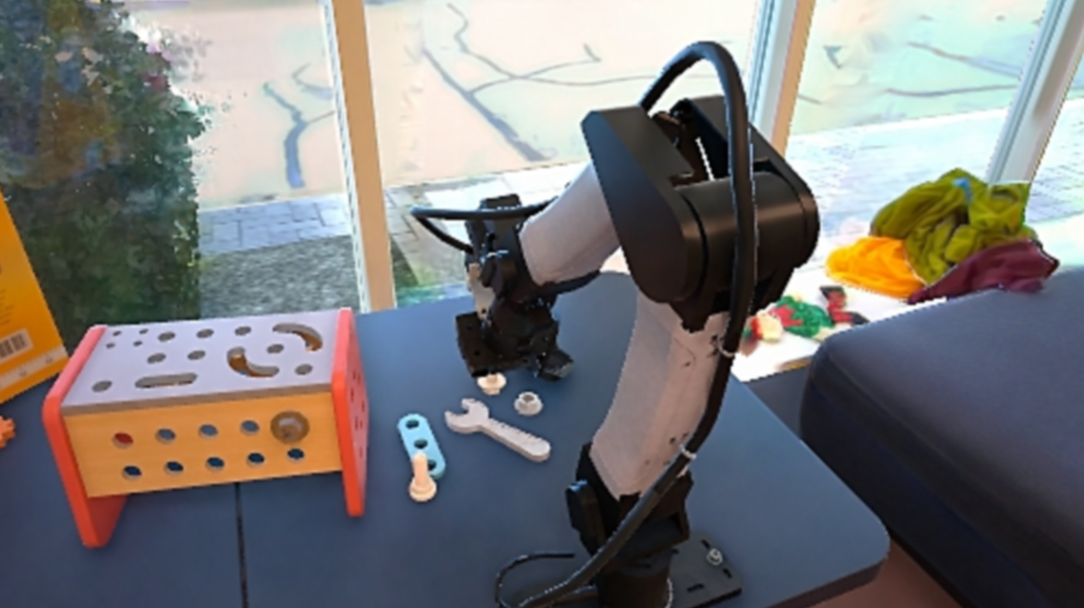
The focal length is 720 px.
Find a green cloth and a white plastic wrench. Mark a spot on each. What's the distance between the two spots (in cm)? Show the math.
Green cloth: pixel (980, 221), depth ≈ 173.5 cm
White plastic wrench: pixel (526, 445), depth ≈ 78.4 cm
Offset across the image ≈ 112.6 cm
Depth offset = 173.5 − 78.4 = 95.1 cm
Distance = √(offset across the image² + depth offset²) = √(112.6² + 95.1²) = 147.4 cm
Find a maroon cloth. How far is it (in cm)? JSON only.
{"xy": [1024, 273], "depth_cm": 166.6}
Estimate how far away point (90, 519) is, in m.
0.639
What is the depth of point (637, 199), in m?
0.394
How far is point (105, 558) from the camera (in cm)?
65.4
